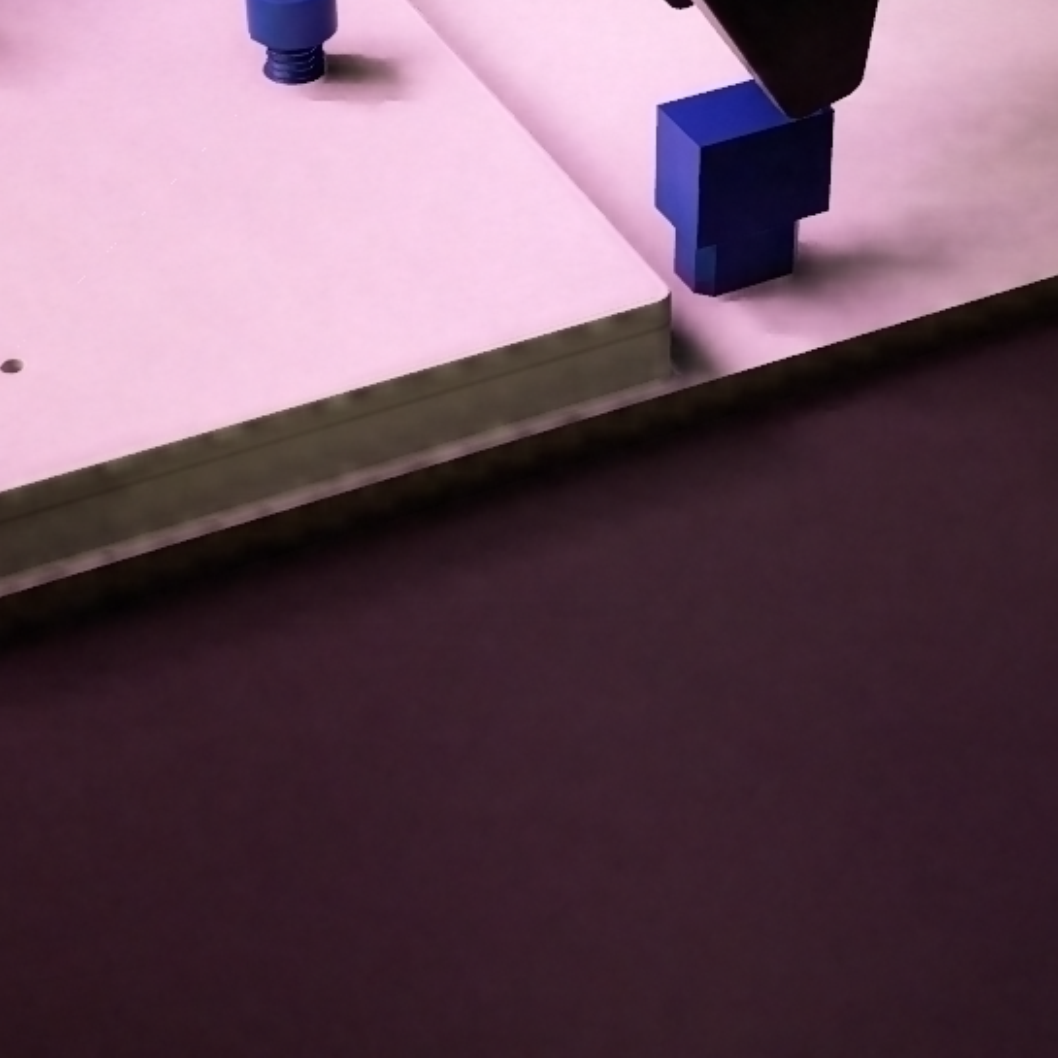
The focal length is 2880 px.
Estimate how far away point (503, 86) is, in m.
0.439
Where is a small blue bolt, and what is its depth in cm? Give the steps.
Position in the image: (290, 8)
Edge pixels: (246, 22), (337, 22)
Apparent size = 337 − 246 = 91 px
True size ≈ 1.3 cm
Depth = focal length × true size / apparent size = 2880 × 1.3 / 91 = 41.1 cm
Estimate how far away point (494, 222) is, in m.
0.384
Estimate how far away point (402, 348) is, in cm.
36.0
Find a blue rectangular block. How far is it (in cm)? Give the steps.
Position in the image: (752, 191)
Edge pixels: (740, 289), (746, 81)
Apparent size = √((746 − 740)² + (289 − 81)²) = 208 px
True size ≈ 2.9 cm
Depth = focal length × true size / apparent size = 2880 × 2.9 / 208 = 40.2 cm
